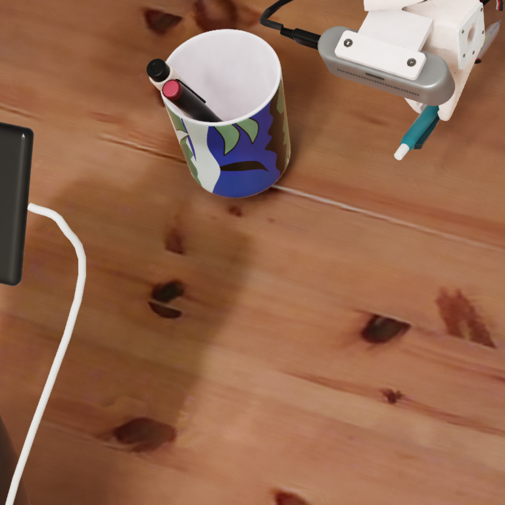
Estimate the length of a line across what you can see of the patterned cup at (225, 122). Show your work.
Actual size ≈ 11.6 cm
Opposite edges: (214, 30), (235, 197)
Size in the image = sqrt((235 - 214)^2 + (197 - 30)^2) = 168 px
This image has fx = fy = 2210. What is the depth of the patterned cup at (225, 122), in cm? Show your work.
Depth = focal length * actual size / size in the image = 2210 * 11.6 / 168 = 152.6 cm
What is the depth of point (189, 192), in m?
1.550
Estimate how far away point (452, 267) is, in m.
1.486
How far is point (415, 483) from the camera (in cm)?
139.4
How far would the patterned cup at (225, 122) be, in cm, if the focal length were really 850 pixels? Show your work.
Depth = focal length * actual size / size in the image = 850 * 11.6 / 168 = 58.7 cm
